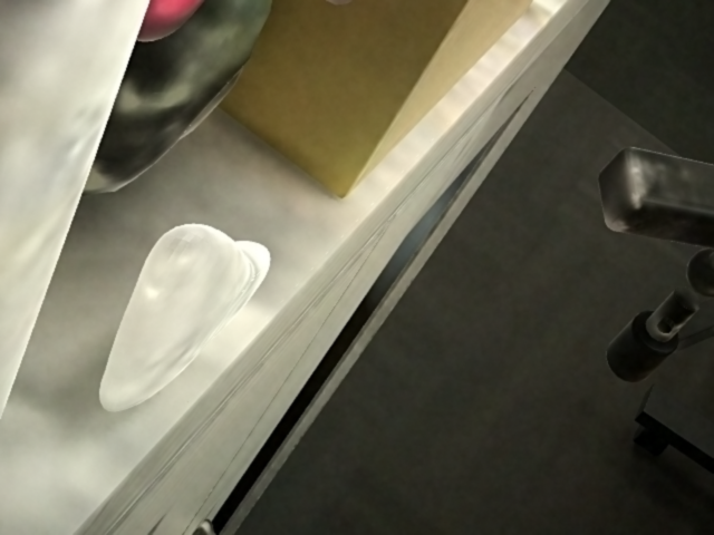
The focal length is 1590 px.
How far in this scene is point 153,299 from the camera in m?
0.376

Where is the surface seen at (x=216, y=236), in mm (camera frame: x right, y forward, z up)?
(-33, 376, 7)

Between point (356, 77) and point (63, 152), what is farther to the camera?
point (356, 77)

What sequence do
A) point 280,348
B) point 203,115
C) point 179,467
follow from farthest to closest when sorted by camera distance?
1. point 280,348
2. point 179,467
3. point 203,115

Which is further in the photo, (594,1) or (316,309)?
(594,1)

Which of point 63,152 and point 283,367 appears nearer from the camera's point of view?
point 63,152

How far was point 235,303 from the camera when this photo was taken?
1.461 feet

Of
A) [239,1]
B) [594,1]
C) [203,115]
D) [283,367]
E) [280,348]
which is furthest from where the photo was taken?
[594,1]

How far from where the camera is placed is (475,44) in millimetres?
594

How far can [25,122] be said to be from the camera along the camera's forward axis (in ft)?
1.032

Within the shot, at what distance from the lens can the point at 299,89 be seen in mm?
537

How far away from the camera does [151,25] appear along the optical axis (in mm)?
391

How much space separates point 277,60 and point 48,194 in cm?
20.7

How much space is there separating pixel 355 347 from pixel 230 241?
29.83 inches

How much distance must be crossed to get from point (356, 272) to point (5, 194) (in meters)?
0.358

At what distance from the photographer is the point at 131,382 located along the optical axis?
0.416m

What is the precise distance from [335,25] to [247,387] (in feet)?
0.464

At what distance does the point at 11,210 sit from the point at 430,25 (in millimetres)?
205

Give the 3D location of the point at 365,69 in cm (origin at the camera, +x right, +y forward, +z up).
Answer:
(0.3, 52.1, 6.5)

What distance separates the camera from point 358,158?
540mm

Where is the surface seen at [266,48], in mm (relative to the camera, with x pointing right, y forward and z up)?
(-31, 535, 74)

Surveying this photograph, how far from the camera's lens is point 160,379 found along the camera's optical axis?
427 mm

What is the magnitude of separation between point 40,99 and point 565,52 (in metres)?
0.724
